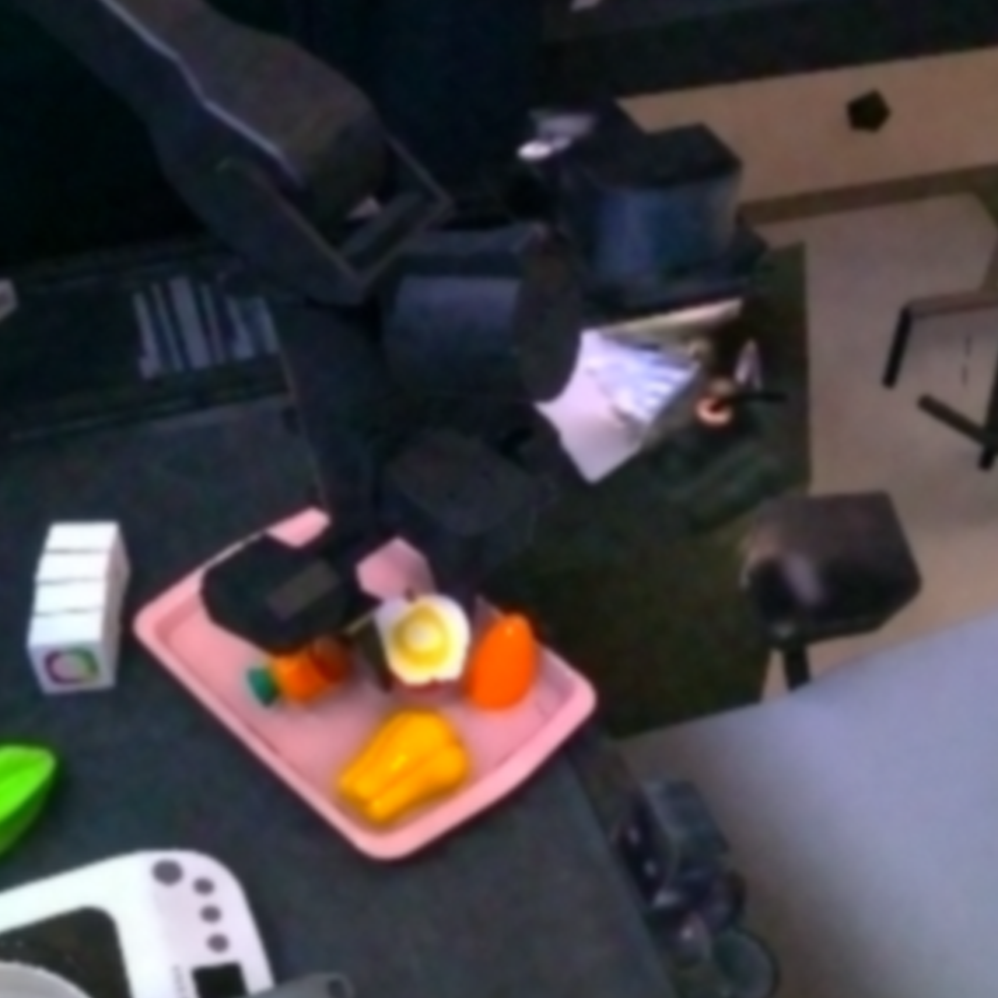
Edge to edge, the bell pepper @ (432,765) spans 56 mm.
The white toy sushi roll slice @ (57,656) and the toy food @ (425,660) sit about 187 mm from each other.
The white toy sushi roll slice @ (57,656) has a width of 41 mm.
The white toy sushi roll slice @ (57,656) is at a depth of 677 mm.
Along the camera's viewing axis, the orange toy food @ (491,663) is 670 mm out.
